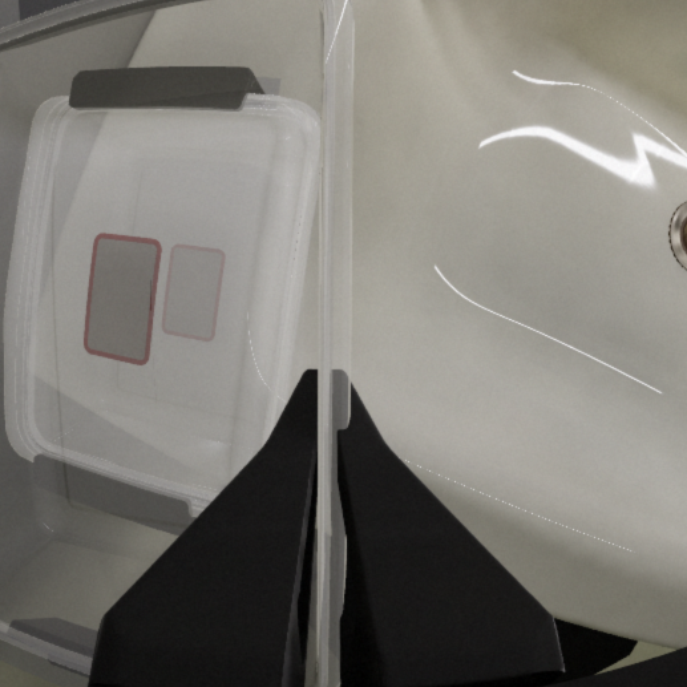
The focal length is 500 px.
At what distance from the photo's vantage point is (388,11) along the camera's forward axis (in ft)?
0.763

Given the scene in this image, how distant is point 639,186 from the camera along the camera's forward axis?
327mm

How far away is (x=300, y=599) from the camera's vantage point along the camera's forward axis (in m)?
0.089

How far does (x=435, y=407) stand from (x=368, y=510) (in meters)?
0.228

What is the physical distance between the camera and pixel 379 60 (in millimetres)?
246

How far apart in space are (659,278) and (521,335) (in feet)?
0.417

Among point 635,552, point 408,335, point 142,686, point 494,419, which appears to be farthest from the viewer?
point 408,335

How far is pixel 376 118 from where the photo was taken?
0.267 metres

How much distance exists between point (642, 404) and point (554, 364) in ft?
0.275

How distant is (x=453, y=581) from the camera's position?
5.0 cm

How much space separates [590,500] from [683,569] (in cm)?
8.0

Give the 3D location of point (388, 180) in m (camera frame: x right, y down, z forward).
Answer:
(0.029, -0.102, 0.299)

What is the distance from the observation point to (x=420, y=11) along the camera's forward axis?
251mm

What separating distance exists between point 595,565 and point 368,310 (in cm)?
20.4

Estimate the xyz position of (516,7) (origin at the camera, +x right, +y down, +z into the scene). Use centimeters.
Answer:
(12.2, -23.1, 27.6)

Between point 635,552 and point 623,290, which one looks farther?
point 623,290

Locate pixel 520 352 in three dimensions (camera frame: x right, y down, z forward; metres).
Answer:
(0.126, 0.007, 0.340)

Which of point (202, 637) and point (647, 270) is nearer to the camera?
point (202, 637)

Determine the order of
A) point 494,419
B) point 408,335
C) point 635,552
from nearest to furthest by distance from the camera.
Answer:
1. point 635,552
2. point 494,419
3. point 408,335

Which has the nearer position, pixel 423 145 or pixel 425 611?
pixel 425 611

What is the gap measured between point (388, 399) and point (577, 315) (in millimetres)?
173

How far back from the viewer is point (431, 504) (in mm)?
63

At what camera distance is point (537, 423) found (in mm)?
304
